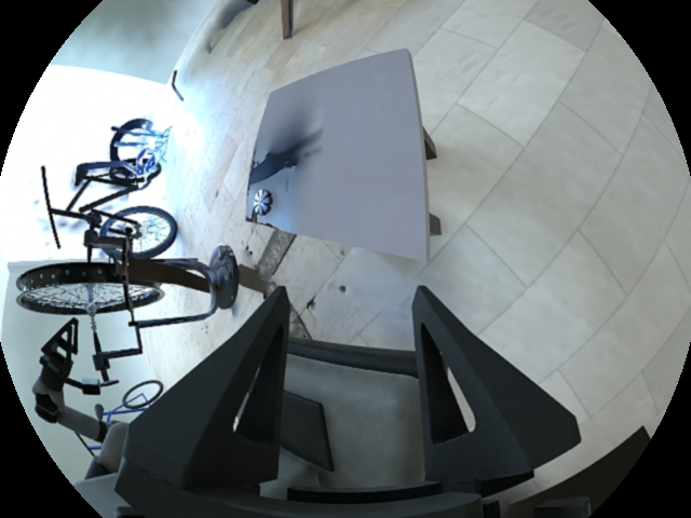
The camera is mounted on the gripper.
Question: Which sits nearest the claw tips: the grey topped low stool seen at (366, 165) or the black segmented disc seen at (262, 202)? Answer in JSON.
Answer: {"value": "grey topped low stool"}

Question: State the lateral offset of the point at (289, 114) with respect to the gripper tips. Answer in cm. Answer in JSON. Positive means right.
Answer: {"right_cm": -7.6}

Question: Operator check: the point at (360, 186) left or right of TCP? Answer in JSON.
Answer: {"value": "right"}

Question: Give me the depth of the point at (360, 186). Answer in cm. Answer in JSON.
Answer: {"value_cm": 22.8}

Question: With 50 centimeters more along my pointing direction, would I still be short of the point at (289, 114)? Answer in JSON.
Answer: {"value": false}

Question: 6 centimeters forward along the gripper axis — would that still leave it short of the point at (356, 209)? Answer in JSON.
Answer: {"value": true}

